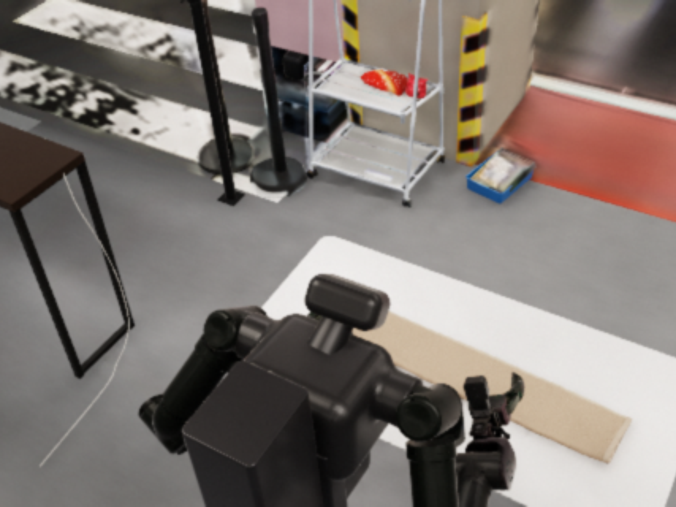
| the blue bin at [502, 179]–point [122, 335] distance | 1.88 meters |
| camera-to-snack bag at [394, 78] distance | 3.97 meters |
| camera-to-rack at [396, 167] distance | 4.20 meters |
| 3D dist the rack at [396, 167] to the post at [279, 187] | 0.58 meters |
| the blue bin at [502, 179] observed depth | 4.06 meters |
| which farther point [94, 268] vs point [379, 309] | point [94, 268] |
